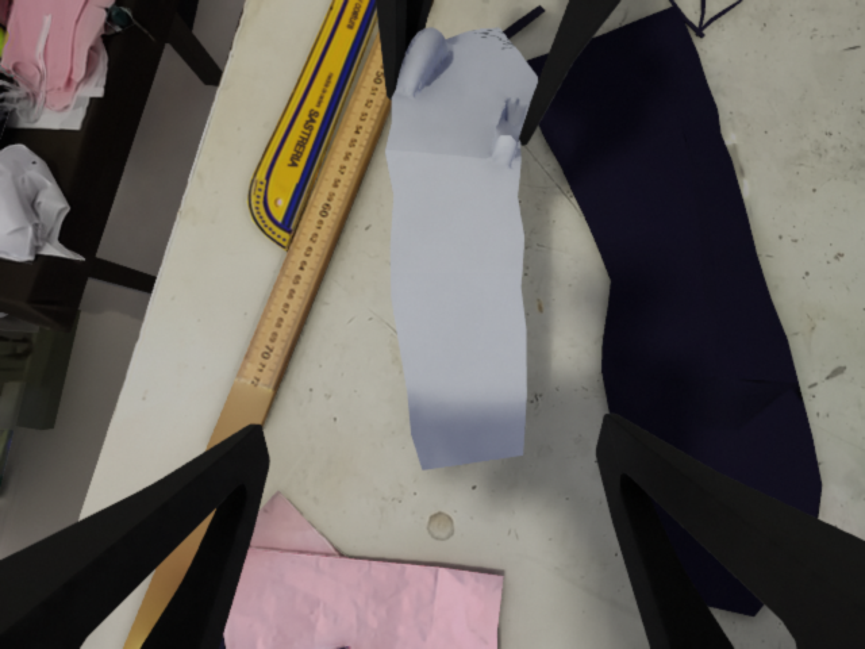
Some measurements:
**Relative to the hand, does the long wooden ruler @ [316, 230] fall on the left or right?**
left

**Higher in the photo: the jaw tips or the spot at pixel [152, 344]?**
the spot at pixel [152, 344]

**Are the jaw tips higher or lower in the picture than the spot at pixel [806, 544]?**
higher

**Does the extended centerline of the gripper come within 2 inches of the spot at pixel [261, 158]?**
no

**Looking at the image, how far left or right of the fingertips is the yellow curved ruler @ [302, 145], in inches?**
left 3.6 inches

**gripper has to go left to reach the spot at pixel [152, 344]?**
yes

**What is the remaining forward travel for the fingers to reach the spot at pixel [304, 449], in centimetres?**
12.5 centimetres

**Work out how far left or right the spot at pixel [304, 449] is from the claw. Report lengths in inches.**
left 3.3 inches

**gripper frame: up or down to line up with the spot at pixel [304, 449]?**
down

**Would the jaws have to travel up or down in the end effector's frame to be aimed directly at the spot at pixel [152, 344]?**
down

